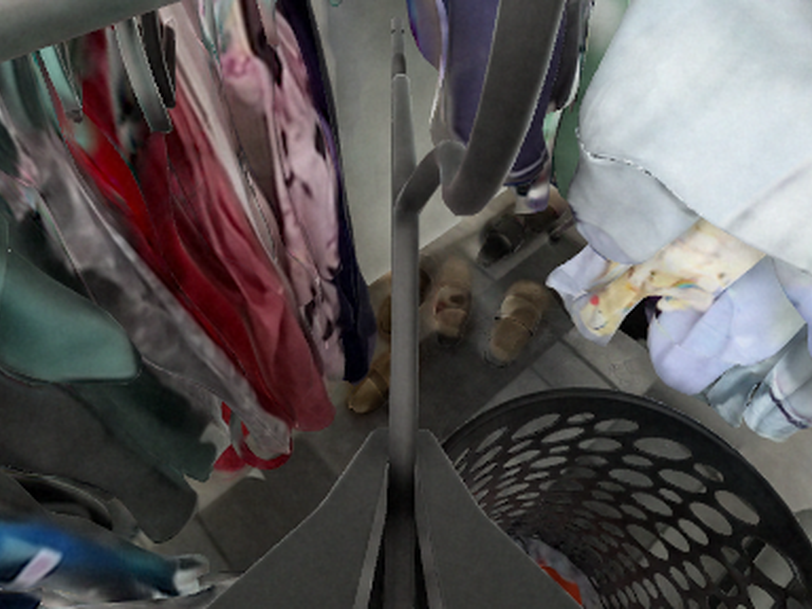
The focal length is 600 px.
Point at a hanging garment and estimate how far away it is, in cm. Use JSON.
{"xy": [297, 125], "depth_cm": 46.7}
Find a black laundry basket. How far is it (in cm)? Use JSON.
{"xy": [794, 542], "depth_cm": 59.0}
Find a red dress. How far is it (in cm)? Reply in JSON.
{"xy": [223, 301], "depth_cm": 48.4}
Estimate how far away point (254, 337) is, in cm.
56.0
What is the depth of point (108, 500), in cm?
112.0
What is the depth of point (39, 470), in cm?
41.1
